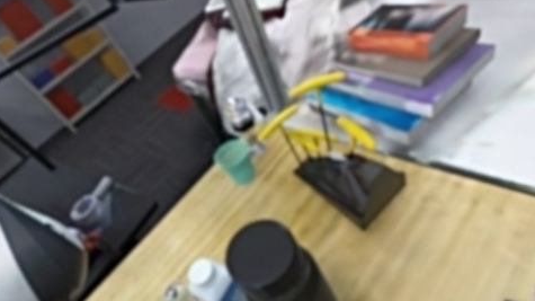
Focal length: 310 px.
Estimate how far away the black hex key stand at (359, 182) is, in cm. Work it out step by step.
Physical size ≈ 13.0 cm
Edge pixels: (327, 155), (387, 205)
Apparent size = √((387 − 327)² + (205 − 155)²) = 78 px
Depth = focal length × physical size ÷ apparent size = 310 × 13.0 ÷ 78 = 51.7 cm
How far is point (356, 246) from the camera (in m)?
0.501
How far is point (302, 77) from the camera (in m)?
0.911
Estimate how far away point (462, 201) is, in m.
0.477
